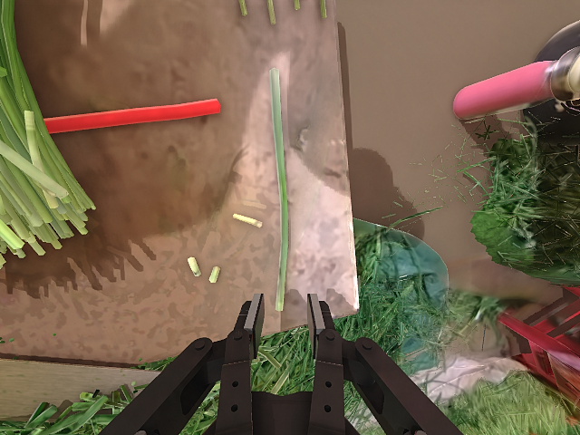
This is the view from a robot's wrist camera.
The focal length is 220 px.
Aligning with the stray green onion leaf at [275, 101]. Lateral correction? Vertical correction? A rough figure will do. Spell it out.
one centimetre left / fifteen centimetres up

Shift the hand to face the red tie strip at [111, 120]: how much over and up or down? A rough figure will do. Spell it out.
fourteen centimetres left / fourteen centimetres up

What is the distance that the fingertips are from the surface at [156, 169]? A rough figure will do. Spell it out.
sixteen centimetres

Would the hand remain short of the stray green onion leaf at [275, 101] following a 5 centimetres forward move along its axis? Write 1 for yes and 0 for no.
1

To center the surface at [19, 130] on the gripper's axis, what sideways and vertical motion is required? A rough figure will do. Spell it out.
sixteen centimetres left / twelve centimetres up

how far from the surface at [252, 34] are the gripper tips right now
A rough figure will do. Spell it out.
twenty-two centimetres

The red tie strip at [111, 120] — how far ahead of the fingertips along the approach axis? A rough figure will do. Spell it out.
five centimetres

